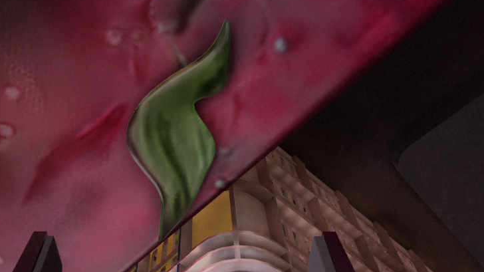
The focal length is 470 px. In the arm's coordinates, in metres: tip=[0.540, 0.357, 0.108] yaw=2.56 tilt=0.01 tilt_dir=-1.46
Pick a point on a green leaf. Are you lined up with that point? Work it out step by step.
Green leaf: at (182, 155)
Where the gripper would land: (186, 175)
Gap right in the picture ≈ -0.001 m
Gap up in the picture ≈ 0.009 m
Picture right, in the arm's axes = (cos(yaw), sin(yaw)) = (cos(2.56), sin(2.56)) = (-0.836, 0.549)
Picture up, in the arm's axes = (-sin(yaw), cos(yaw)) = (-0.549, -0.836)
Move = gap right · picture right + gap up · picture up = -0.001 · (-0.836, 0.549) + 0.009 · (-0.549, -0.836) = (-0.004, -0.008) m
Target = tip + move = (0.540, 0.357) + (-0.004, -0.008) = (0.536, 0.349) m
Distance to move = √((-0.004)² + (-0.008)²) = 0.009 m
Lined up (within 0.02 m)? 0.009 < 0.02, so yes
